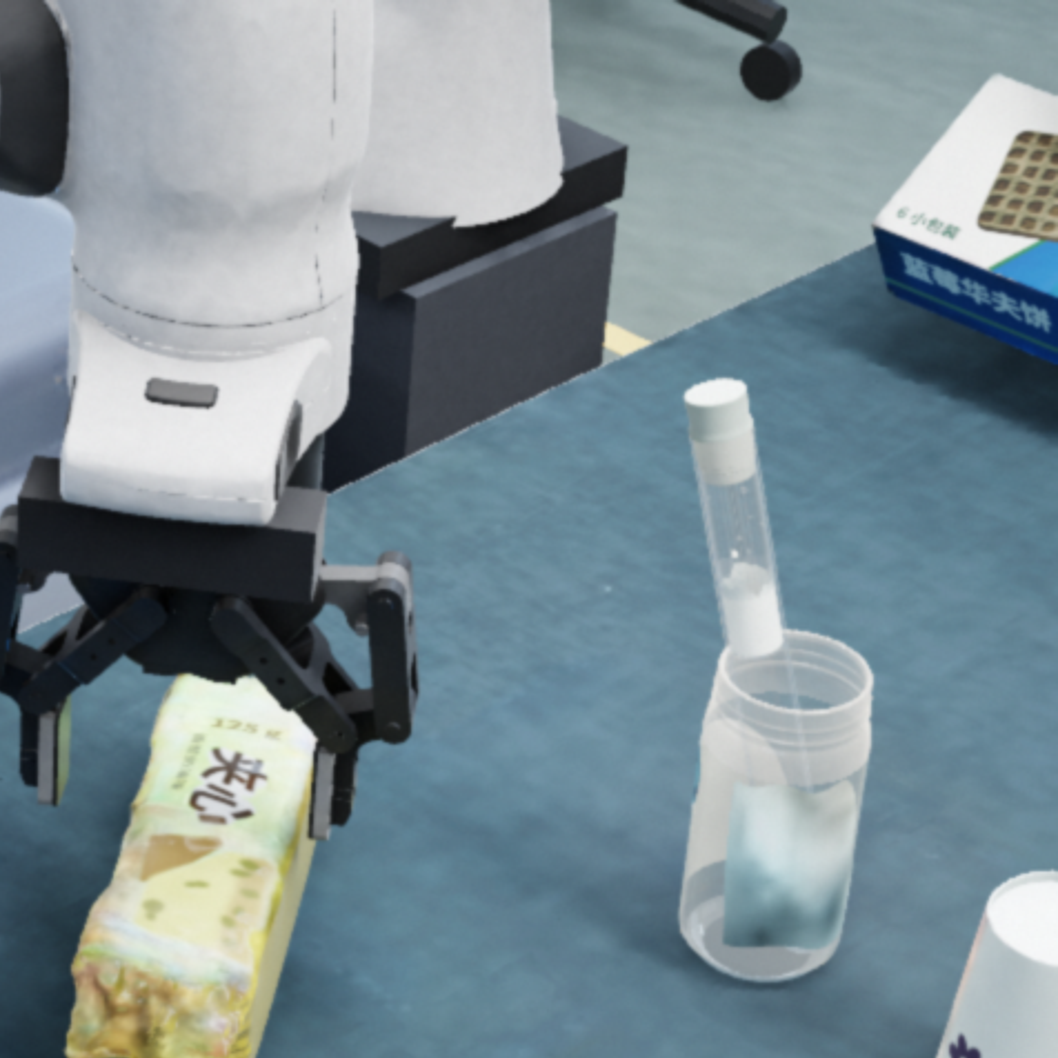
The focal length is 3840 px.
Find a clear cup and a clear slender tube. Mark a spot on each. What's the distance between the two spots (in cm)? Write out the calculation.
Clear cup: at (759, 754), depth ~ 127.6 cm
Clear slender tube: at (747, 518), depth ~ 125.6 cm
Offset across the image ~ 7.7 cm
Depth offset = 127.6 - 125.6 = 2.0 cm
Total distance = sqrt(offset across the image**2 + depth offset**2) = sqrt(7.7**2 + 2.0**2) = 8.0 cm
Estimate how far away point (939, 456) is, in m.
1.651
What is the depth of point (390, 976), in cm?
132.3
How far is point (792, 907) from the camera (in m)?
1.305
